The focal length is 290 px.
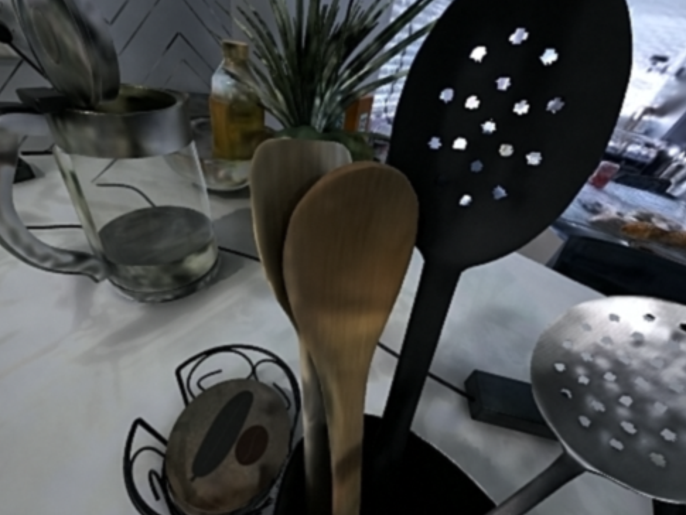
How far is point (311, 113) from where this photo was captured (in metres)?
0.45

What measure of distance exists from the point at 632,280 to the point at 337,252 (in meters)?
0.85

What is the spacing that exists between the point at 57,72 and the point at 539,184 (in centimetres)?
37.7

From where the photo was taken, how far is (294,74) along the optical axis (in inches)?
15.91

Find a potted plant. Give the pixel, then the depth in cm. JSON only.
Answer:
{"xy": [310, 99], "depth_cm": 44.2}

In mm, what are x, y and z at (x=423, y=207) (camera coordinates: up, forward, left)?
(23, 129, -36)

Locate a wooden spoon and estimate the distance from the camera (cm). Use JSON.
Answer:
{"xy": [343, 258], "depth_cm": 11.6}

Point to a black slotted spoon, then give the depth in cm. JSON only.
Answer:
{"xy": [596, 67], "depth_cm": 9.3}

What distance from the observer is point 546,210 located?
0.353 ft

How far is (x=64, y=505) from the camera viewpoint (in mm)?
223

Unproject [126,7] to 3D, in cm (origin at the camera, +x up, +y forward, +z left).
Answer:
(55.0, 61.7, 47.7)

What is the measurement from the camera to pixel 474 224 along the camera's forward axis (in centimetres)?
12.3

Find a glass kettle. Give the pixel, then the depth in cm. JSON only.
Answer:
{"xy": [118, 159], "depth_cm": 26.6}

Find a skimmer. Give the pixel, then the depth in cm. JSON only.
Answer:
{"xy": [577, 452], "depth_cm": 13.0}

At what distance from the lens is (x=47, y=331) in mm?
325

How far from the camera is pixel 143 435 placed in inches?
10.48

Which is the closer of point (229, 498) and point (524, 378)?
point (229, 498)

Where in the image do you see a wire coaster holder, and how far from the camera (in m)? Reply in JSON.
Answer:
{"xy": [147, 514], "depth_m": 0.170}

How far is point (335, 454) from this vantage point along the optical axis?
15.1 centimetres

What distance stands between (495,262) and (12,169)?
68.4 cm

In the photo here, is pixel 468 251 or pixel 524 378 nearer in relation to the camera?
pixel 468 251

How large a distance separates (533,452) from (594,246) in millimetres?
548

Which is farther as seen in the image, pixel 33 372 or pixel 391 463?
pixel 33 372
